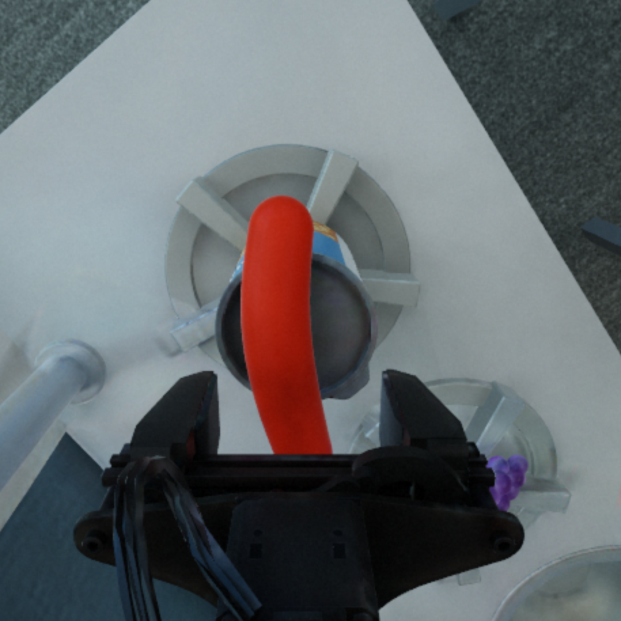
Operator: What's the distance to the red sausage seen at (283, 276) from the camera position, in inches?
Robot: 7.6
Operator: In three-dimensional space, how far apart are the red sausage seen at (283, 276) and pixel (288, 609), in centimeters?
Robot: 11.3
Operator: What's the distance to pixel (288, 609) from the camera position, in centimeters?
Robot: 9.7
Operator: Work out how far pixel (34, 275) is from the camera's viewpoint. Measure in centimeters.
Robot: 31.5
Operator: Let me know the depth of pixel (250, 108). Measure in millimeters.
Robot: 292
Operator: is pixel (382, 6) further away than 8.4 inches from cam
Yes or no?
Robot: Yes.
